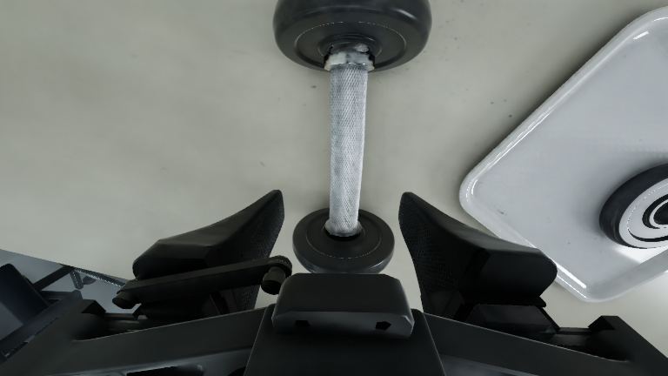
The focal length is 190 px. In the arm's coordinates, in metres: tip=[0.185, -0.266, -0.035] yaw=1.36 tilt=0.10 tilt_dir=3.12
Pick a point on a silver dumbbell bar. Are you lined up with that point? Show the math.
Silver dumbbell bar: pixel (347, 90)
Going straight down, the gripper lands at: (341, 189)
Gap right in the image ≈ 0.002 m
Gap up in the image ≈ 0.069 m
Image right, in the arm's axes = (cos(yaw), sin(yaw)) = (cos(1.36), sin(1.36)) = (0.209, 0.978)
Image up, in the arm's axes = (-sin(yaw), cos(yaw)) = (-0.978, 0.209)
Move = gap right × image right + gap up × image up = 0.002 × (0.209, 0.978) + 0.069 × (-0.978, 0.209) = (-0.067, 0.016) m
Target = tip + move = (0.185, -0.266) + (-0.067, 0.016) = (0.118, -0.250) m
Distance to move = √((-0.067)² + 0.016²) = 0.069 m
Lined up (within 0.02 m)? 0.069 ≥ 0.02, so no
